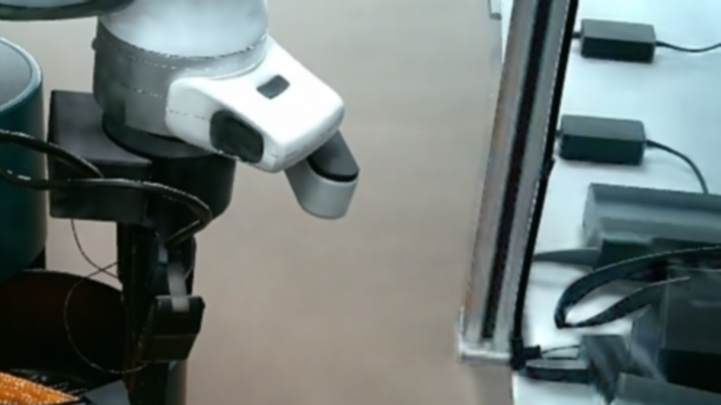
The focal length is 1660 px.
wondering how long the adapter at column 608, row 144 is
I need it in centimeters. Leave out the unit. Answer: 9
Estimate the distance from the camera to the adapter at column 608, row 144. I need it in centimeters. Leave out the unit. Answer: 172
